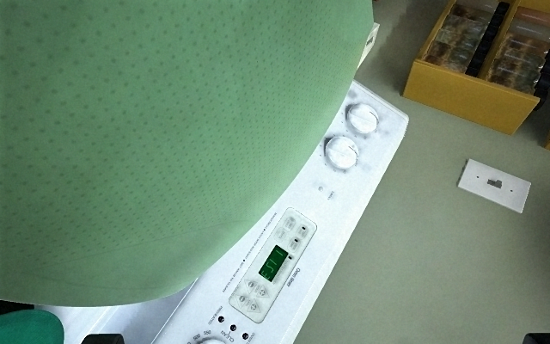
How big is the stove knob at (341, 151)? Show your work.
Physical size ≈ 5.1 cm
Opposite edges: (330, 140), (353, 164)
Size in the image = √((353 − 330)² + (164 − 140)²) = 33 px
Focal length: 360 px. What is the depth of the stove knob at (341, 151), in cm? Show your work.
Distance from the camera = focal length × physical size ÷ size in the image = 360 × 5.1 ÷ 33 = 55.6 cm
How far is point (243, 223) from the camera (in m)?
0.199
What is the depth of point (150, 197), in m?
0.112
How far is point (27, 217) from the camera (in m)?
0.086
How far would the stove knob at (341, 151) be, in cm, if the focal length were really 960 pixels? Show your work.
Distance from the camera = focal length × physical size ÷ size in the image = 960 × 5.1 ÷ 33 = 148.4 cm
